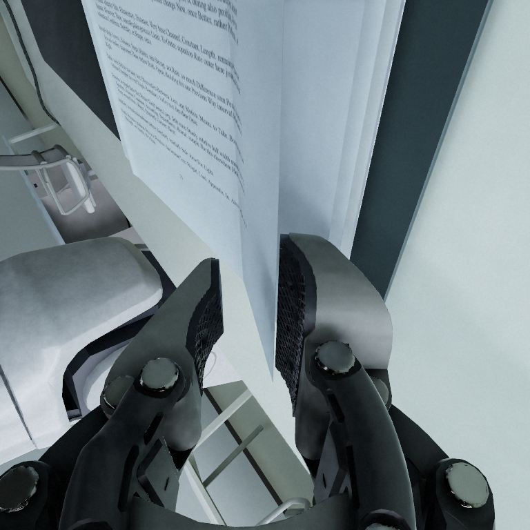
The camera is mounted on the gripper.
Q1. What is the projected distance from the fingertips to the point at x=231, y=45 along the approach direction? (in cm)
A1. 4

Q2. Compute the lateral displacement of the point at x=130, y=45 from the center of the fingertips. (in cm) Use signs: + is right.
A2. -5

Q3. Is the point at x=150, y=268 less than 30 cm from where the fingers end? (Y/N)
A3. N

